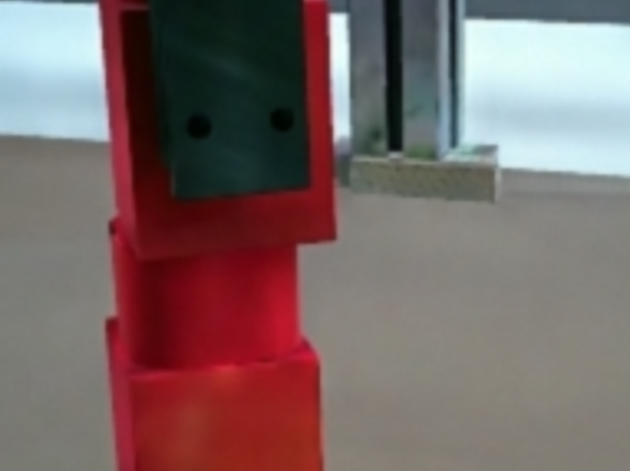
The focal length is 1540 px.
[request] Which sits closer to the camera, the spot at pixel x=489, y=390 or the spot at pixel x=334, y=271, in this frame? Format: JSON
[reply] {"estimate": "spot at pixel x=489, y=390"}
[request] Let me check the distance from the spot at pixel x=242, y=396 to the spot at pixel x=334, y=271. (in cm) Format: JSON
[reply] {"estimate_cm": 29.2}
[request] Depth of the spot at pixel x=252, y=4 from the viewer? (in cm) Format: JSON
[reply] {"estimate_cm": 21.6}
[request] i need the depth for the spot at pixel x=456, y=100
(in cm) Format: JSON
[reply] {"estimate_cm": 65.7}
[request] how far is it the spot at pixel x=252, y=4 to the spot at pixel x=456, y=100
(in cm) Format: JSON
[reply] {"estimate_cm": 44.7}
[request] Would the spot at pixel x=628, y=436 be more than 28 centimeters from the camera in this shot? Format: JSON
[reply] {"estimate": true}
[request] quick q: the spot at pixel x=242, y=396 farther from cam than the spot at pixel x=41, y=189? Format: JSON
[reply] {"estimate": false}
